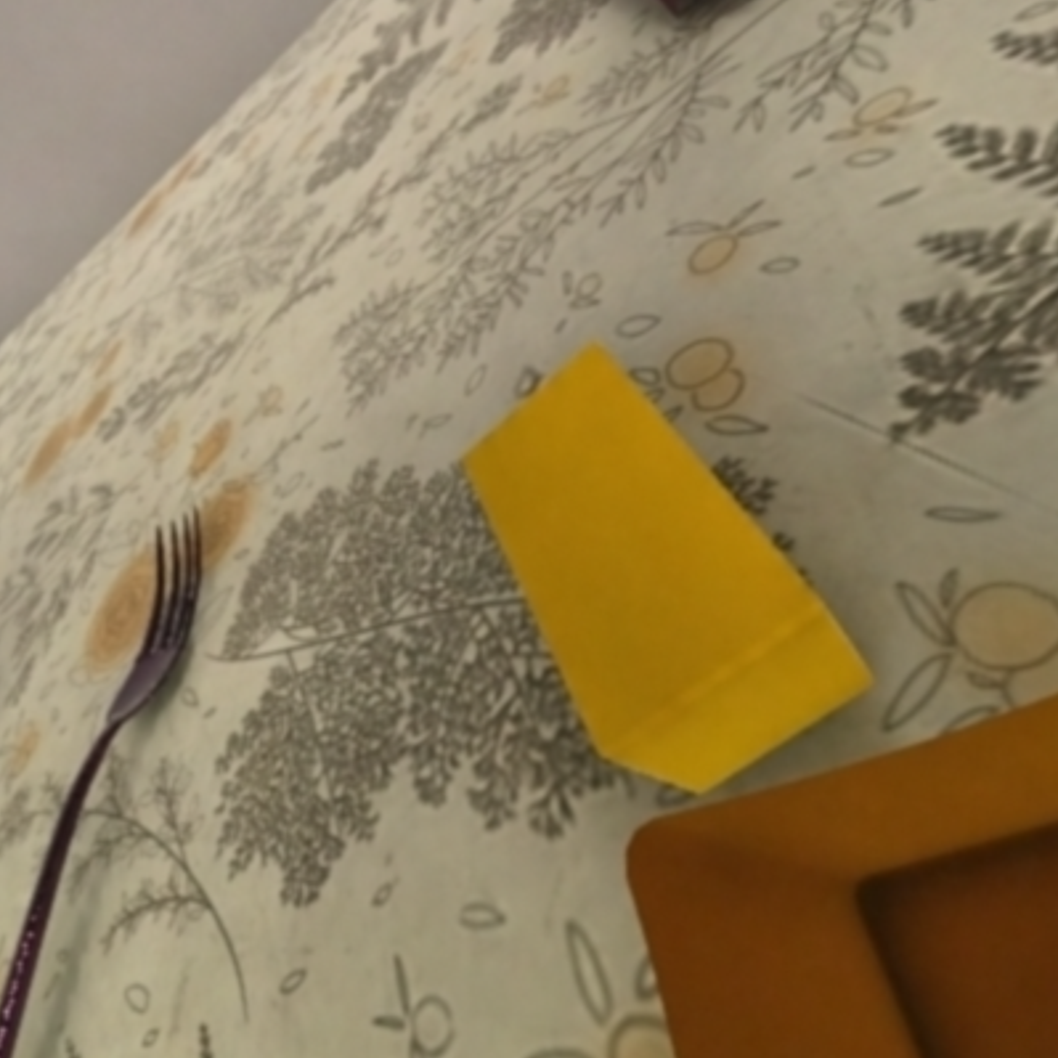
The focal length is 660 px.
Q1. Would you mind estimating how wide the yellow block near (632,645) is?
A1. The yellow block near (632,645): about 0.025 meters.

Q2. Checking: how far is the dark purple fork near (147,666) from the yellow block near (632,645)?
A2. Close to 0.153 meters.

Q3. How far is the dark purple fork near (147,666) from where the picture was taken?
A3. That's 0.171 meters.

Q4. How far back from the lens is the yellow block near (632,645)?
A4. It's roughly 0.066 meters from the lens.

